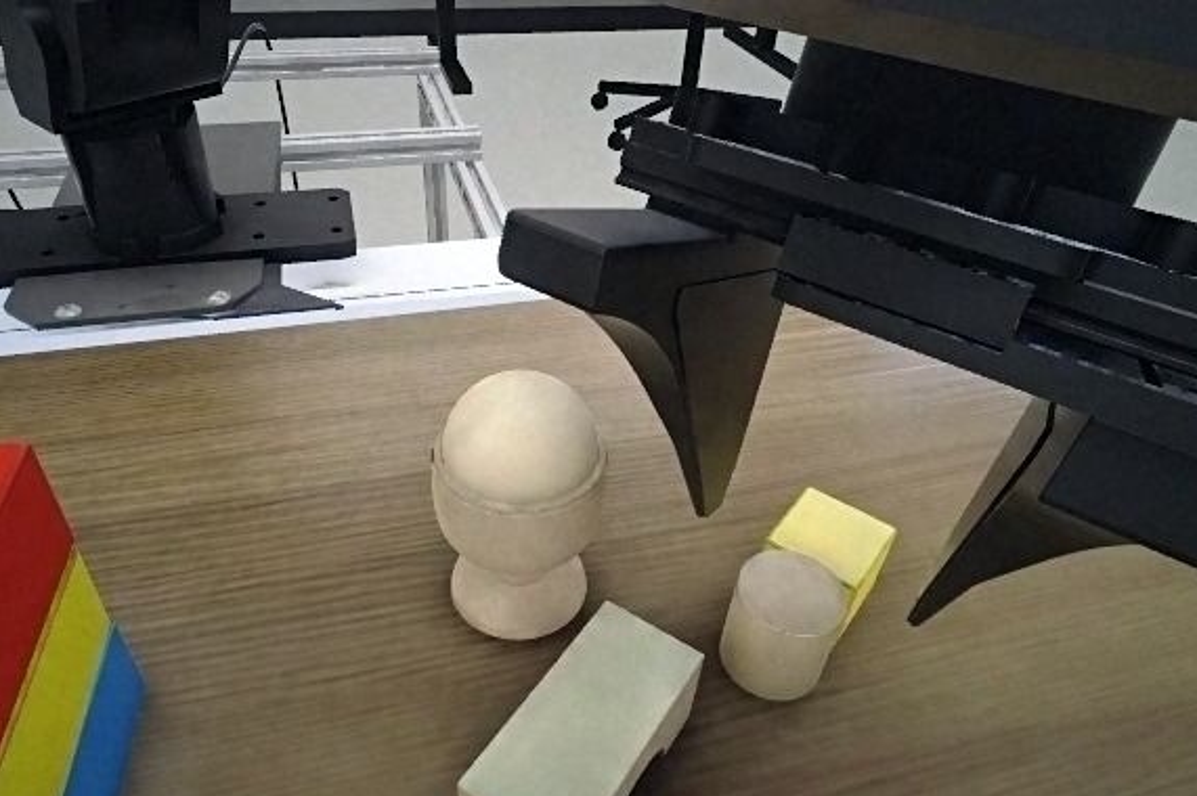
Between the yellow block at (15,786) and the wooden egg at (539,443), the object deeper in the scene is the wooden egg.
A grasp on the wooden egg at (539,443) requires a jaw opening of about 0.039 meters.
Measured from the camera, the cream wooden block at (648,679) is 0.197 meters away.
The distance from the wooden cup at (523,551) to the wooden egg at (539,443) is 0.030 meters.
